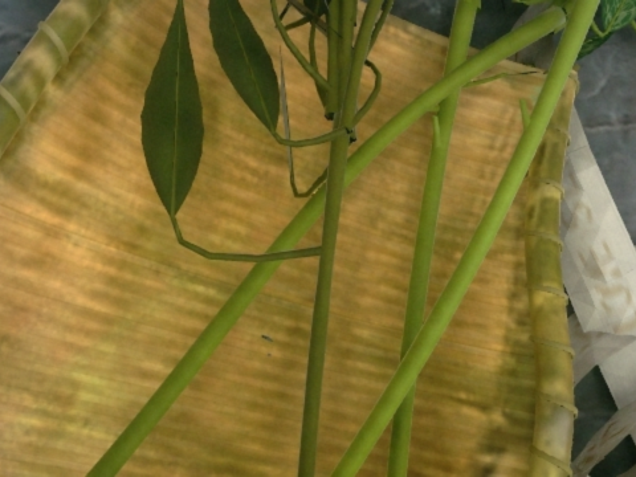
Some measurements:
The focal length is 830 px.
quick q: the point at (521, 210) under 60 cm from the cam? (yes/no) Yes.
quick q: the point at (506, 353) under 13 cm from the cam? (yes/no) No.
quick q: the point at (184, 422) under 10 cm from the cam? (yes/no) No.
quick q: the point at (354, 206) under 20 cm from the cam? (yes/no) No.
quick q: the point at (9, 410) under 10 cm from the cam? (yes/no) No.
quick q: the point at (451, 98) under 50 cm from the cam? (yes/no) Yes.
